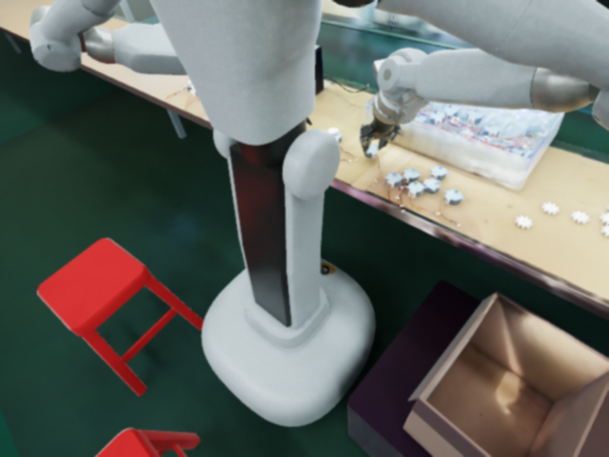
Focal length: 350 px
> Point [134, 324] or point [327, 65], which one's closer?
Point [327, 65]
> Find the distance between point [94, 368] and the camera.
4.7 feet
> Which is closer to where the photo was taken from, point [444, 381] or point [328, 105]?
Point [444, 381]
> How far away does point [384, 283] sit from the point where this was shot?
5.1 feet
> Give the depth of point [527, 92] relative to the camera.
1.4 feet
